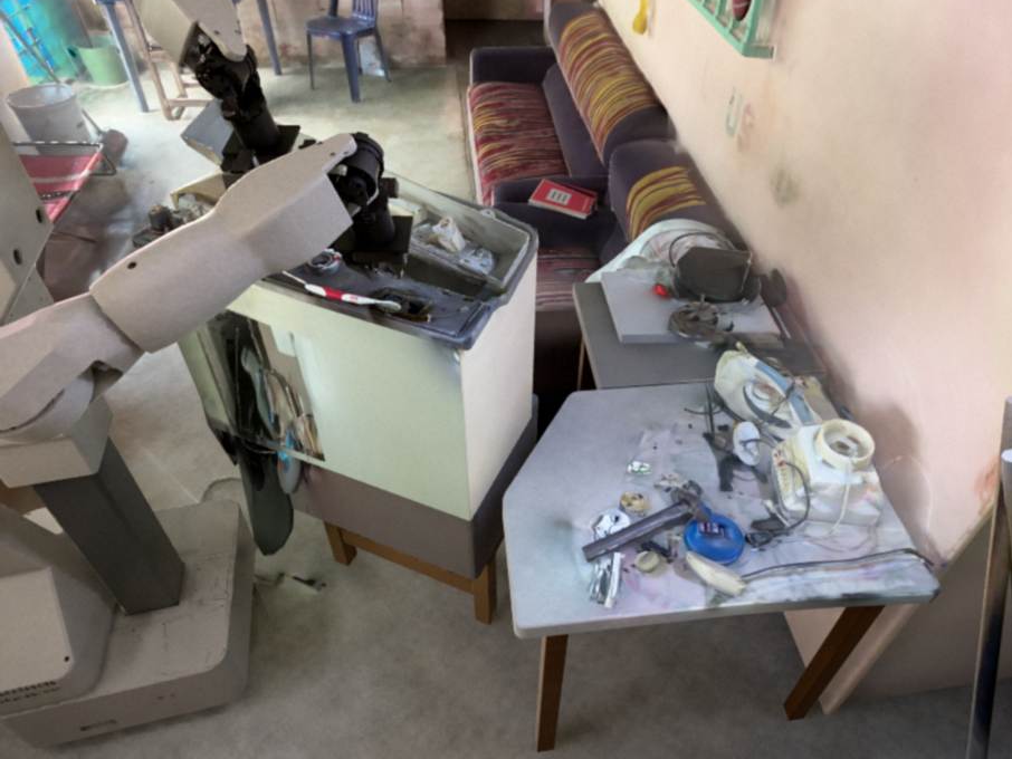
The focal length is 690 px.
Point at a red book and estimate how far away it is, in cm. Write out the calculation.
Location: (564, 199)
Edges: (535, 191), (590, 209)
Apparent size = sqrt((590 - 535)^2 + (209 - 191)^2) = 58 px
Actual size ≈ 24.1 cm
Distance = focal length * actual size / apparent size = 690 * 24.1 / 58 = 286.7 cm
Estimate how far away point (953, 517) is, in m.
1.33
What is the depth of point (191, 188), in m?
1.30
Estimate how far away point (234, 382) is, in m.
1.49
